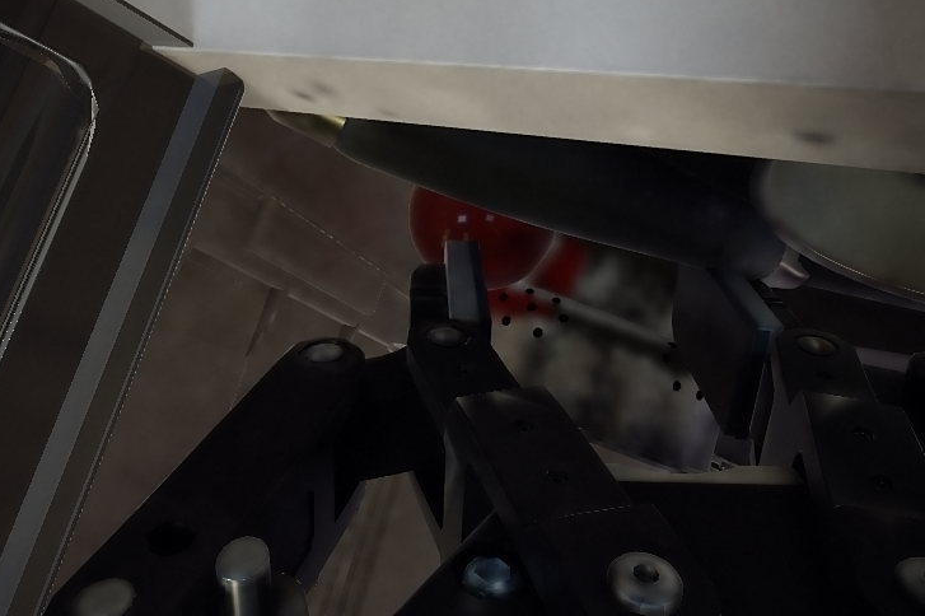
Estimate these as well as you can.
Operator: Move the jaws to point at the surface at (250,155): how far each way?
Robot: 7.0 centimeters to the left; 2.3 centimeters up
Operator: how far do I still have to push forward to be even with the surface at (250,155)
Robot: 2.3 centimeters
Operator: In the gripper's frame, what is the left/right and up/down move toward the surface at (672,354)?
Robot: 3.0 centimeters to the right; 2.8 centimeters down
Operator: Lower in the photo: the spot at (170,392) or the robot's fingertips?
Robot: the spot at (170,392)
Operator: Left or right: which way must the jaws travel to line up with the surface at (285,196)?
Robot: left
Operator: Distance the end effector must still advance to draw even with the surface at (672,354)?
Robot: 1.8 centimeters
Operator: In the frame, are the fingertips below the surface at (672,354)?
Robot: no
